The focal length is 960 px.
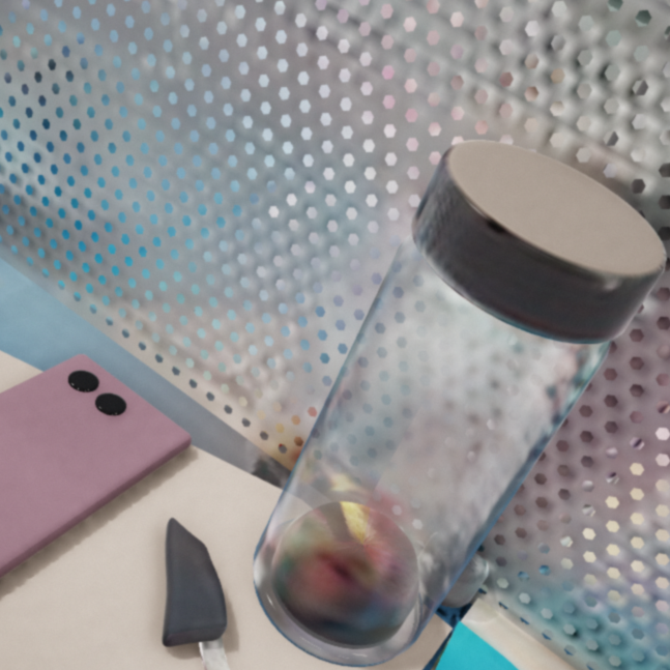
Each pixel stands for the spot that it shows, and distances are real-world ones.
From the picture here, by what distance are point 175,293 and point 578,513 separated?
0.210m

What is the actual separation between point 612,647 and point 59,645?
0.226 metres

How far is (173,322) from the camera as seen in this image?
46.5 centimetres

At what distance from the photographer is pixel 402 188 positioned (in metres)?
0.379

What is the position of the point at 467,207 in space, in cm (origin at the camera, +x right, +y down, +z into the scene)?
(3.8, -3.7, 27.7)

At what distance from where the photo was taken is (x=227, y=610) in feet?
1.245

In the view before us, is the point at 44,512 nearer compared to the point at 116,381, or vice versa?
the point at 44,512

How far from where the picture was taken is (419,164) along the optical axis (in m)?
0.372

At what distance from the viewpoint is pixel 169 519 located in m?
0.406

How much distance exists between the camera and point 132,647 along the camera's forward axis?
352 mm

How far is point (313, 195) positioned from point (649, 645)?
0.234m

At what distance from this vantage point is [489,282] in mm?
277

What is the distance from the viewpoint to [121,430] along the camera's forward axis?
1.390 feet

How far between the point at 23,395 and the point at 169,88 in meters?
0.148

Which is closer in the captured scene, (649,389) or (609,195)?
(609,195)

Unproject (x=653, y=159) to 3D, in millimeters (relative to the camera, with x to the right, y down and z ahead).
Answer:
(110, -60, 329)

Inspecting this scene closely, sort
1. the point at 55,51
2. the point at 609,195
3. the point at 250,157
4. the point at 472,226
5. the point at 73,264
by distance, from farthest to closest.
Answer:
the point at 73,264
the point at 55,51
the point at 250,157
the point at 609,195
the point at 472,226
